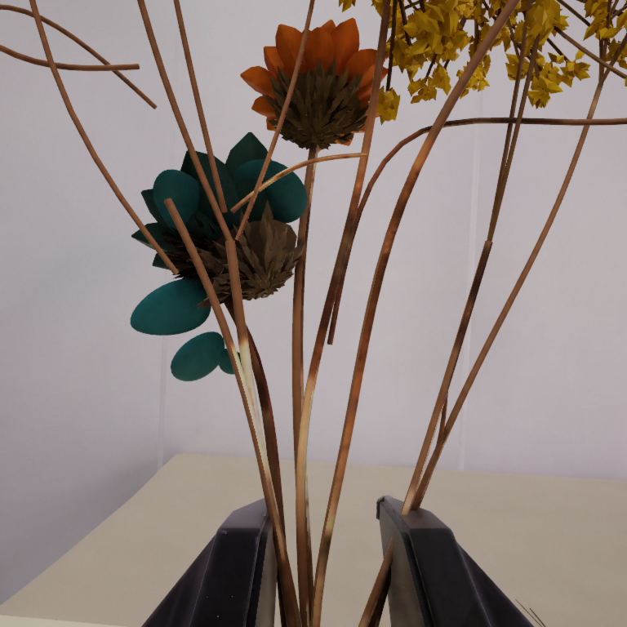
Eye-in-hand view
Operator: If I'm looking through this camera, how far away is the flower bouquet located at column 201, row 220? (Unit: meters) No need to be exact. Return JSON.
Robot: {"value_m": 0.10}
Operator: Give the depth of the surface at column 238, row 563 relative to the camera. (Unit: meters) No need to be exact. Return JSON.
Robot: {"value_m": 0.07}
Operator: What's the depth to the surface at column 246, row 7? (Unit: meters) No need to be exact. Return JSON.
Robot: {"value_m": 0.74}
